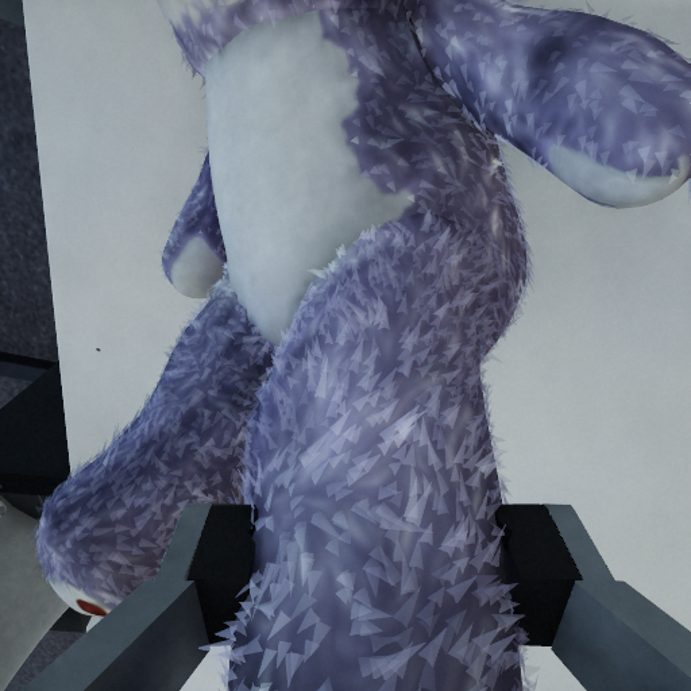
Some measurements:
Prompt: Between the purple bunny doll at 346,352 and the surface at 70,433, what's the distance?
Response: Close to 0.354 m.

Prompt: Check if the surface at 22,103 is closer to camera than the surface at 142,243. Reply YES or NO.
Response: NO.

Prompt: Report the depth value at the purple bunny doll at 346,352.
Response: 0.092 m or so.

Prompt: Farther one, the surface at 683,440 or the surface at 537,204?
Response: My answer is the surface at 683,440.

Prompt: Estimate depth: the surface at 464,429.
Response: Its depth is about 0.087 m.

